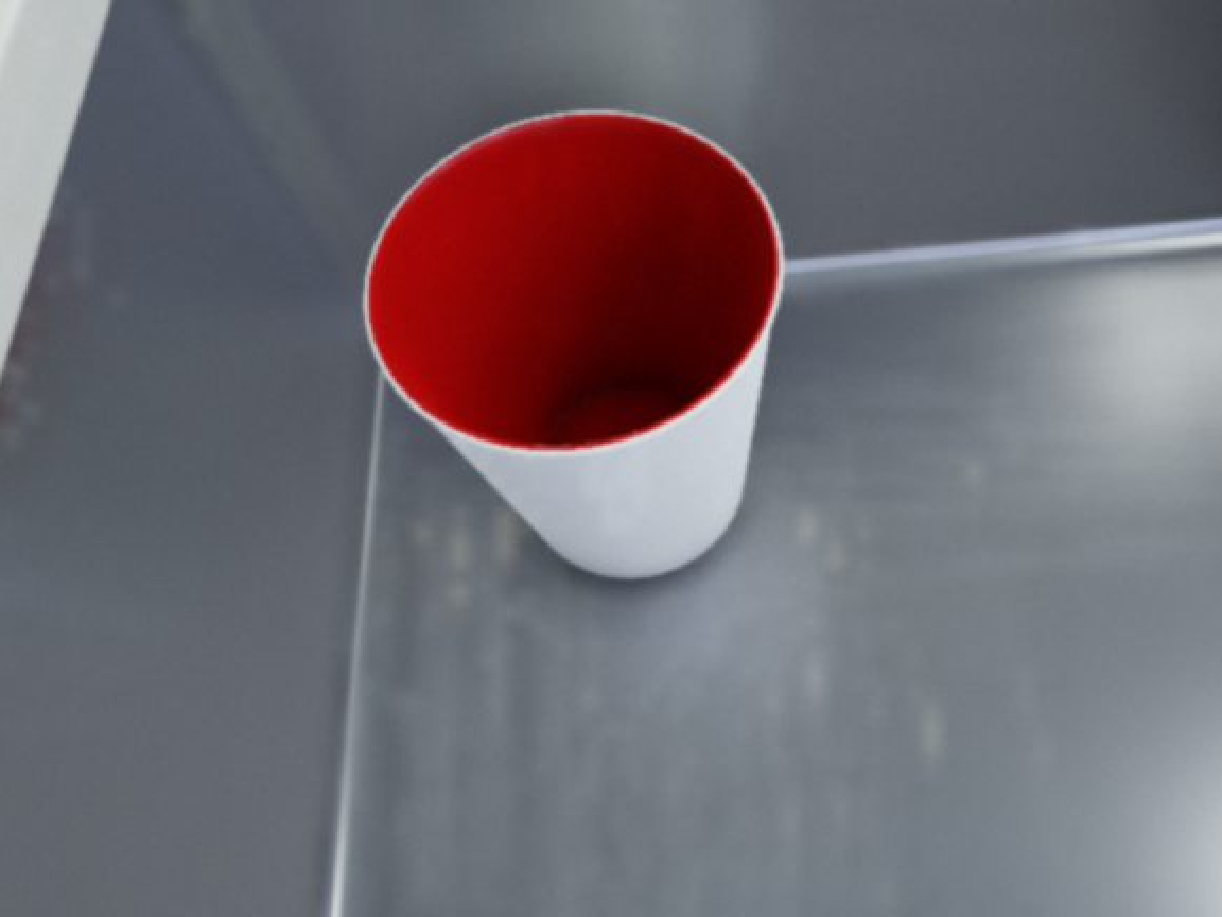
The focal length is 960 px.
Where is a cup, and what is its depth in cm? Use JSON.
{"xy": [531, 243], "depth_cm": 25.5}
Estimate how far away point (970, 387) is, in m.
0.312
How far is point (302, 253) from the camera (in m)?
0.282
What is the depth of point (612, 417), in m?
0.310
